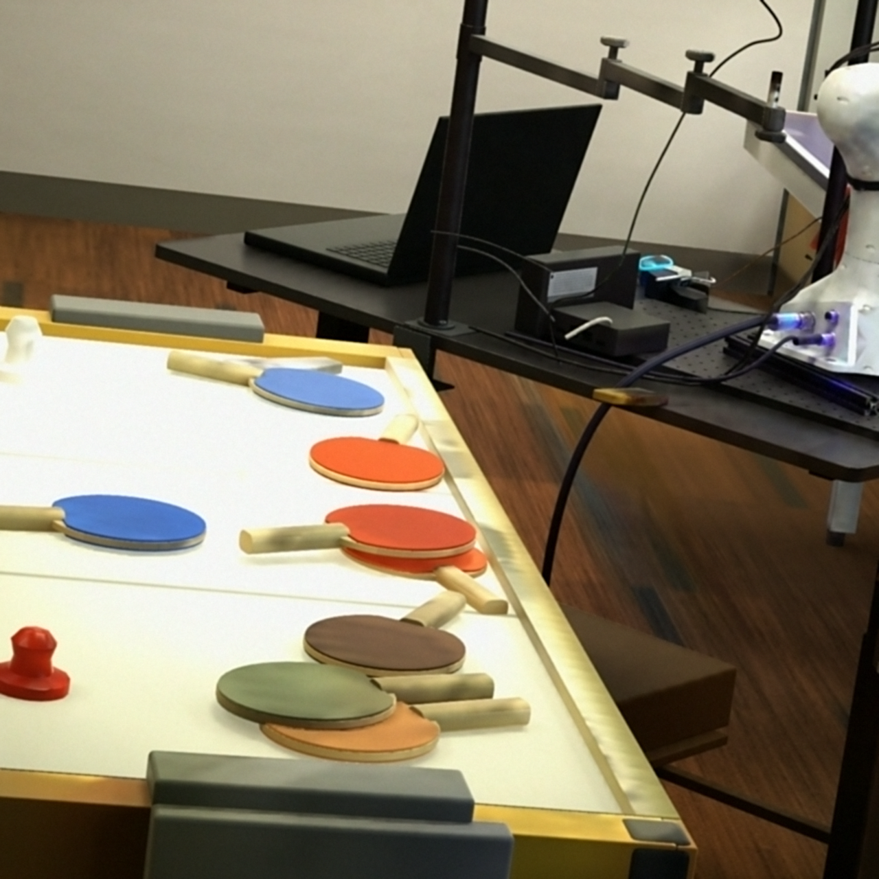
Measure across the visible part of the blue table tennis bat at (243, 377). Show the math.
Actual size ≈ 26.4 cm
Opposite edges: (167, 362), (384, 406)
Size in pixels = √((384 - 167)² + (406 - 362)²) = 221 px
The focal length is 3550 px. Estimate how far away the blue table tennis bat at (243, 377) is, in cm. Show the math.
Distance from the camera = focal length · actual size / size in pixels = 3550 · 26.4 / 221 = 424.1 cm
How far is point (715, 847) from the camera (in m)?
5.03
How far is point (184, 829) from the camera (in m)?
2.77
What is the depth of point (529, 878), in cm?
286.2
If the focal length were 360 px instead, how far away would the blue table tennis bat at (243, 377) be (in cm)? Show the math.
Distance from the camera = focal length · actual size / size in pixels = 360 · 26.4 / 221 = 43.0 cm
